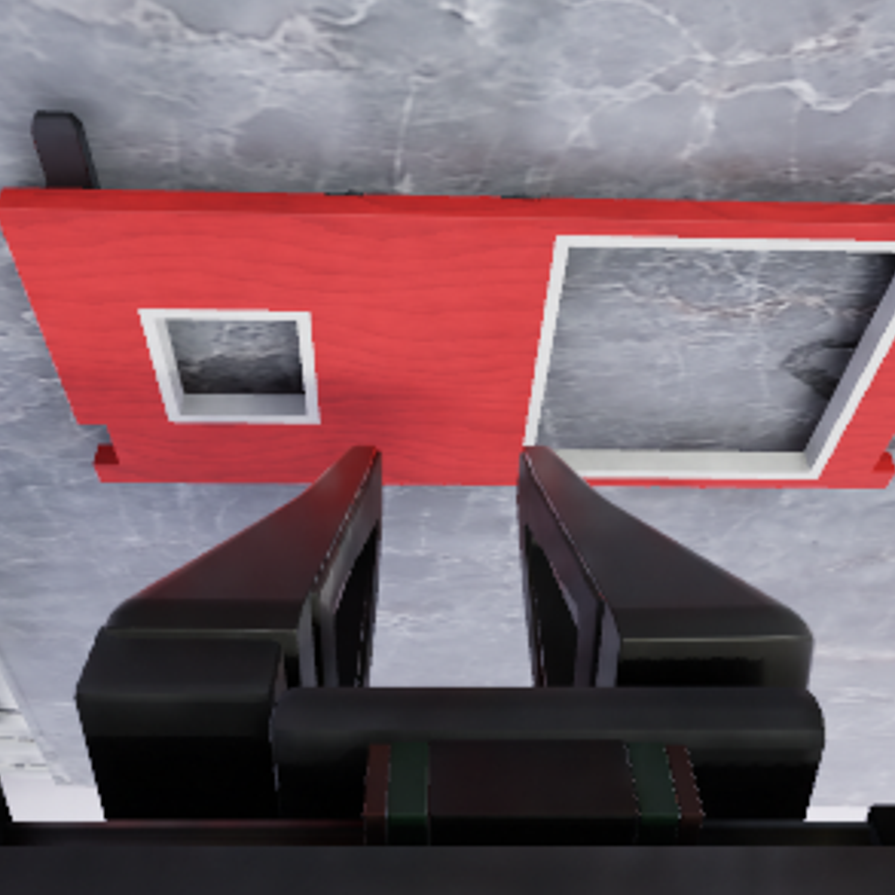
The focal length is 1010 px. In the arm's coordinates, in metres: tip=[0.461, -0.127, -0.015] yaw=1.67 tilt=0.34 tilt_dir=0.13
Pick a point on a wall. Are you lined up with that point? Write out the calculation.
Wall: at (404, 380)
Spot straight below the gripper: (447, 337)
Gap right in the image ~ -0.009 m
Gap up in the image ~ -0.013 m
Image right, in the arm's axes = (cos(yaw), sin(yaw)) = (cos(1.67), sin(1.67)) = (-0.099, 0.995)
Image up, in the arm's axes = (-sin(yaw), cos(yaw)) = (-0.995, -0.099)
Move = gap right * image right + gap up * image up = -0.009 * (-0.099, 0.995) + (-0.013) * (-0.995, -0.099) = (0.014, -0.008) m
Goal = tip + move = (0.461, -0.127) + (0.014, -0.008) = (0.475, -0.135) m
Distance to move = sqrt(0.014**2 + (-0.008)**2) = 0.016 m
Lined up (within 0.02 m)? 0.016 < 0.02, so yes
